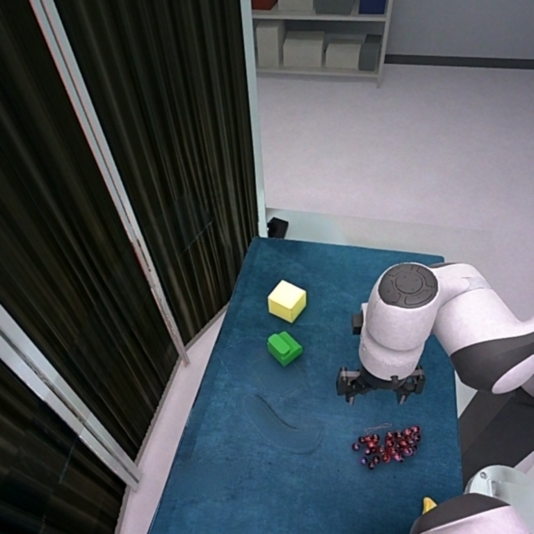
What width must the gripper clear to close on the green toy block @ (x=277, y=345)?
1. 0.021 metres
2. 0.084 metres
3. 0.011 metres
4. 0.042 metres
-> 2. 0.084 metres
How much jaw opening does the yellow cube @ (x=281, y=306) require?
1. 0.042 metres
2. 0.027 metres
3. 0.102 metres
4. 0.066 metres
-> 3. 0.102 metres
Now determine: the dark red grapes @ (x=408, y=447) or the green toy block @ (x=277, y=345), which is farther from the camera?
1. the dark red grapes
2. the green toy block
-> 2. the green toy block
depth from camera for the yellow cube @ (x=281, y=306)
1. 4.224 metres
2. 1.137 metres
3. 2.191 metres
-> 2. 1.137 metres
